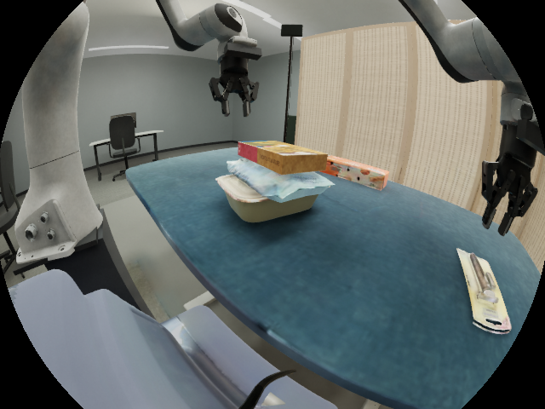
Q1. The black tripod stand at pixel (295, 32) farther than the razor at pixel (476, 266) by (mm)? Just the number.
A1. 809

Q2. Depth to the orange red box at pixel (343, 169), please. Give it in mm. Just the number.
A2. 585

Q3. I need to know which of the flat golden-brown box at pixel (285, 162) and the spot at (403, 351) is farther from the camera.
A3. flat golden-brown box at pixel (285, 162)

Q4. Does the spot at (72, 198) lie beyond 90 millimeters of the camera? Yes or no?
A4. yes

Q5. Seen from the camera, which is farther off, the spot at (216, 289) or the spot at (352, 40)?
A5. spot at (352, 40)

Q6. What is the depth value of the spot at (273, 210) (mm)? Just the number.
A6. 312

